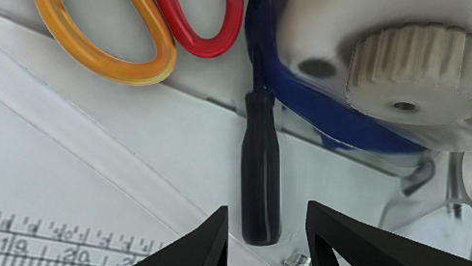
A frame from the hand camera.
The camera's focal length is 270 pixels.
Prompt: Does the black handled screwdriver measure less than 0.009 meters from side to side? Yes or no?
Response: no

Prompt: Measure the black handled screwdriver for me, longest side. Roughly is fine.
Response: 0.11 meters

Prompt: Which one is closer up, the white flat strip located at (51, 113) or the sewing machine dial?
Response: the sewing machine dial

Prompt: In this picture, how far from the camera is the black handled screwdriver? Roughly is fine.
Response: 0.14 meters

